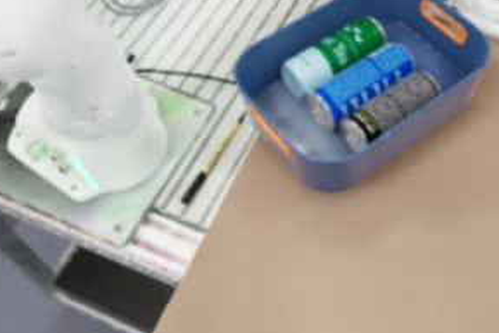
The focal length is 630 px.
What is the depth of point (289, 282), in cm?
66.3
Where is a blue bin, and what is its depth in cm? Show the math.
Location: (282, 116)
Opposite edges: (266, 141), (453, 8)
Size in pixels = √((453 - 266)² + (141 - 8)²) = 229 px
Physical size ≈ 29.2 cm
Distance = focal length × physical size / size in pixels = 630 × 29.2 / 229 = 80.3 cm
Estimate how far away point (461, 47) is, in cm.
80.4
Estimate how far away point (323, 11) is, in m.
0.80
